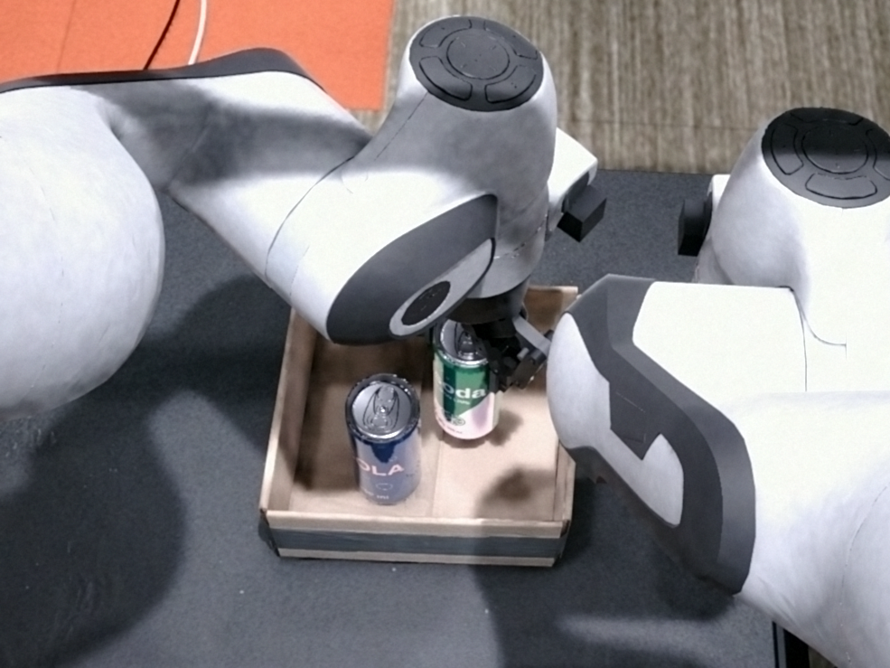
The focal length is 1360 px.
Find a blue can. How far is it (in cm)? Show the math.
Position in the image: (379, 443)
Edge pixels: (348, 440), (420, 436)
Size in pixels = √((420 - 348)² + (440 - 436)²) = 72 px
Real size ≈ 5.1 cm
Depth = focal length · real size / size in pixels = 1360 · 5.1 / 72 = 96.3 cm
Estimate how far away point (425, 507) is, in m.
1.05
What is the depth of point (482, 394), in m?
0.98
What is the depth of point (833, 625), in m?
0.42
